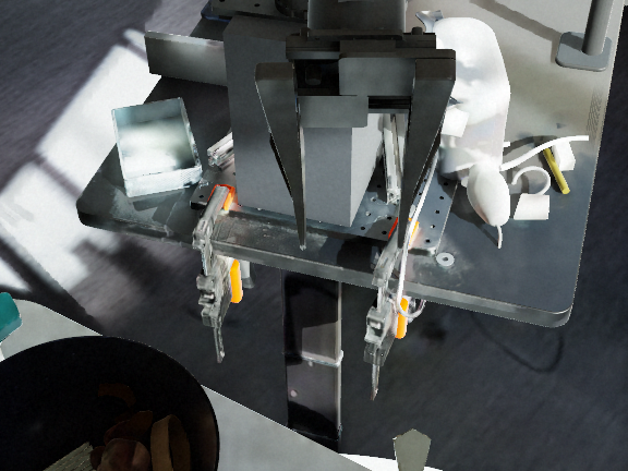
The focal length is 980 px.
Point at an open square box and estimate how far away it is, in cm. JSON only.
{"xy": [148, 147], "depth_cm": 130.0}
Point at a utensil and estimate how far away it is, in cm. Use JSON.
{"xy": [415, 450], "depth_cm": 56.9}
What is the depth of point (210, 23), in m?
1.508
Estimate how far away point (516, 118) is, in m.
1.285
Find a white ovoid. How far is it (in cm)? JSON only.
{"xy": [485, 200], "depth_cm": 112.3}
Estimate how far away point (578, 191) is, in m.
1.178
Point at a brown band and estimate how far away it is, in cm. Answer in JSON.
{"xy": [161, 441], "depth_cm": 58.7}
